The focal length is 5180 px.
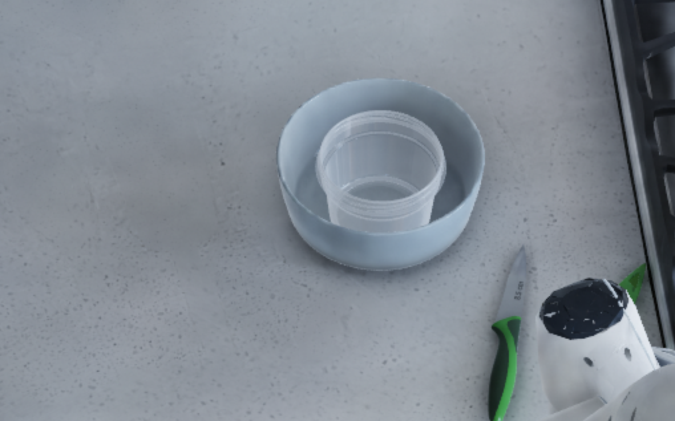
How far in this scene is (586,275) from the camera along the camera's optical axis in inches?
173.54

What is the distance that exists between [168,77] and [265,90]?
8.7cm

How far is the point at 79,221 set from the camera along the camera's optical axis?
4.444 m

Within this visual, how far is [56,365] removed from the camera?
14.235 ft

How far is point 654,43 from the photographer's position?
14.838 ft

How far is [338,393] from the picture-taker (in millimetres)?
4322

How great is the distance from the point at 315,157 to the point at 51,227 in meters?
0.237

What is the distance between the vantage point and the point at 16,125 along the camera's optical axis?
4515 millimetres

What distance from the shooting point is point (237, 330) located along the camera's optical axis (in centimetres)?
436.6

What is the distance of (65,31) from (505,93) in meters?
0.395

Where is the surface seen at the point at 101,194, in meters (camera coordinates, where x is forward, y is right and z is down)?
(4.464, -0.203, -0.014)

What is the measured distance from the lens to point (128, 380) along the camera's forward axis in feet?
14.204

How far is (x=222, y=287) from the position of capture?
439.6cm

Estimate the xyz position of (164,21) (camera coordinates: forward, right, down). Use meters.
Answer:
(4.597, -0.154, -0.167)

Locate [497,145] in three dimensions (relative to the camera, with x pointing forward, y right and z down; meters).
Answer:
(4.504, 0.139, -0.057)

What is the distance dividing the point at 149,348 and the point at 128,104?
27.7cm
